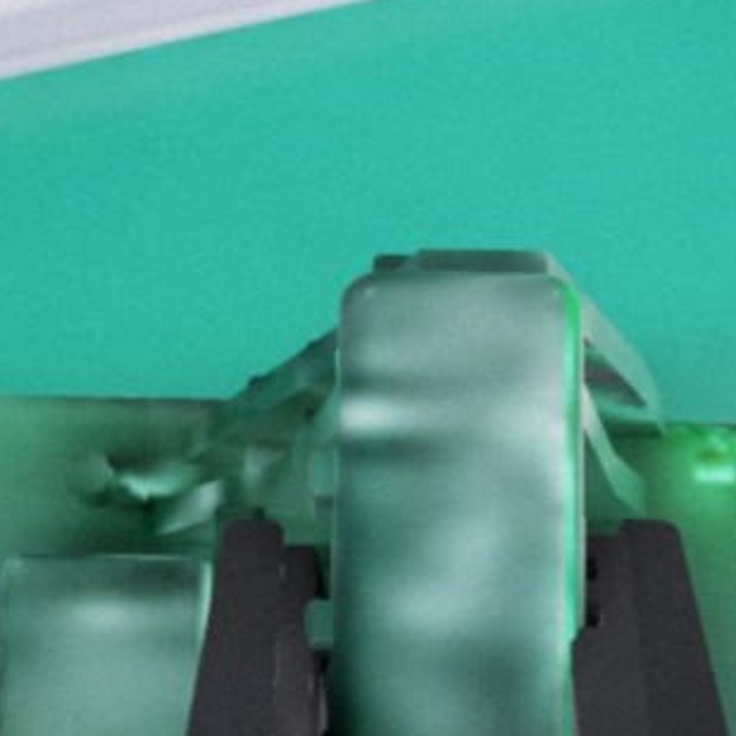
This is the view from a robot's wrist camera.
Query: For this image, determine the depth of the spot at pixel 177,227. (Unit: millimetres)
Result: around 243 millimetres
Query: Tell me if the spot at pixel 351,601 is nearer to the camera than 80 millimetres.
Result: no
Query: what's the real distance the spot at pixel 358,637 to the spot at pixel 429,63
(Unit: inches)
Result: around 5.2 inches
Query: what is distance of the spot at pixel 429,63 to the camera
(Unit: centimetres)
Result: around 24.8 centimetres
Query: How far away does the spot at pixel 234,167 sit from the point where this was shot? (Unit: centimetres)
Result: around 24.5 centimetres
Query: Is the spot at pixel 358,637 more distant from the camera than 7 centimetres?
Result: yes
